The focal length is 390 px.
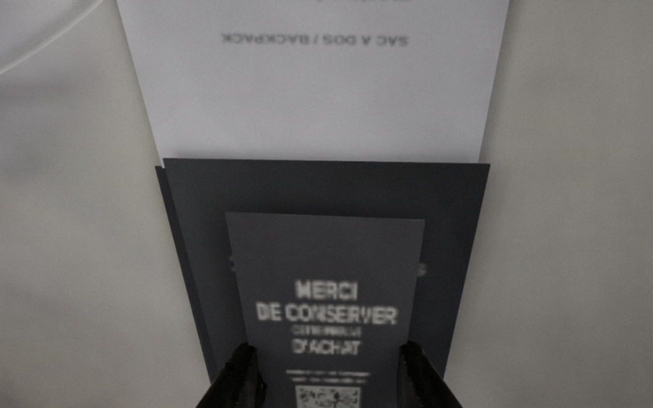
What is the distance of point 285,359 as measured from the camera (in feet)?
0.313

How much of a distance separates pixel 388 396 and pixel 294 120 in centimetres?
7.6

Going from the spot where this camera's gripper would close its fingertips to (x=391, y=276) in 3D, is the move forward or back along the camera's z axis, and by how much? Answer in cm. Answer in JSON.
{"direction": "back", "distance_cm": 1.7}

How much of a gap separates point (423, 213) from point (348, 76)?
0.118 feet

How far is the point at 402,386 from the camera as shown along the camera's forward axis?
0.297 feet

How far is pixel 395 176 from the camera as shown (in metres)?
0.087

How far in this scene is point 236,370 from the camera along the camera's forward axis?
0.275 ft

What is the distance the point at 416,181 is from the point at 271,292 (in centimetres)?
4.0

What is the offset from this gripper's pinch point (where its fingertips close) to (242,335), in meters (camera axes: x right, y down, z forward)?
(-0.025, -0.001, 0.015)

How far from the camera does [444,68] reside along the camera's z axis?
0.261 feet

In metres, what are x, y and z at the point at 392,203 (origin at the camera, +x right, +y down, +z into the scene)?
(0.015, 0.000, 0.090)

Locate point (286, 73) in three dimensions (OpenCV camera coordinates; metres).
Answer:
(-0.008, -0.027, 0.080)

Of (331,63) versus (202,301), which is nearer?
(331,63)

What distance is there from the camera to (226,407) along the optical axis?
2.86 inches

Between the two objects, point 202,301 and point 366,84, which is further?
point 202,301

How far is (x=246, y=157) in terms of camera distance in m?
0.090

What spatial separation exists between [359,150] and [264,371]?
60mm

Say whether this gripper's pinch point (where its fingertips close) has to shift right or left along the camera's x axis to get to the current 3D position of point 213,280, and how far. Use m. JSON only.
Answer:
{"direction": "left", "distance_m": 0.030}

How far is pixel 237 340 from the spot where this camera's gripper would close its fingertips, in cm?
3.1

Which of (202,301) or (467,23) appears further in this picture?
(202,301)

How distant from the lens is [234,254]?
7.8 centimetres

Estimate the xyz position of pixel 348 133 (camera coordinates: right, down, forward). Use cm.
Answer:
(0.5, -1.6, 8.7)

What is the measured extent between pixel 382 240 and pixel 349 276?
1.1 cm

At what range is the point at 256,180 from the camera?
0.088 metres

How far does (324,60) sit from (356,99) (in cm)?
1.0
